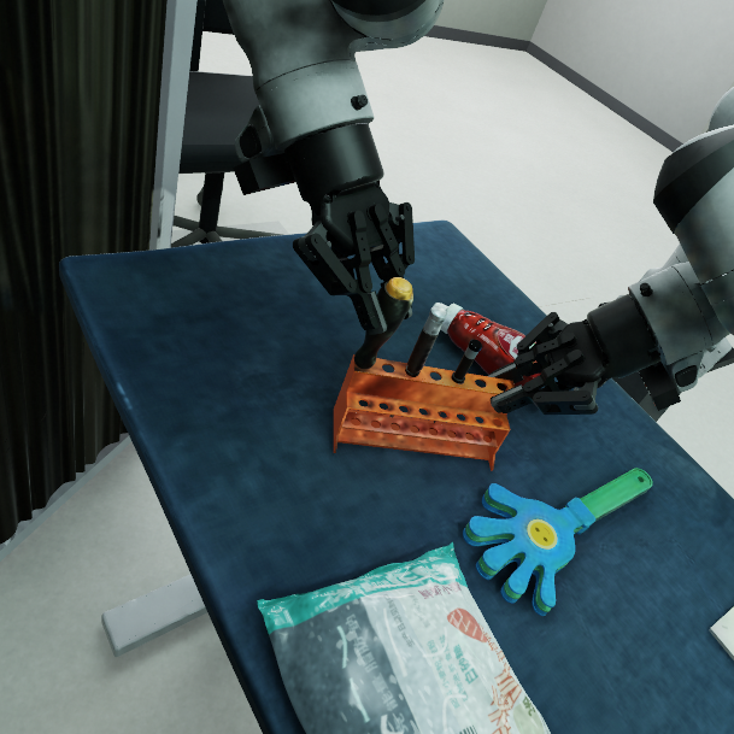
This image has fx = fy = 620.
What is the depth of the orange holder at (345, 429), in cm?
65.6
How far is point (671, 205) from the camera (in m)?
0.511
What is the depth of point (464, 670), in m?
0.454
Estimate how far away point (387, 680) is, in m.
0.432
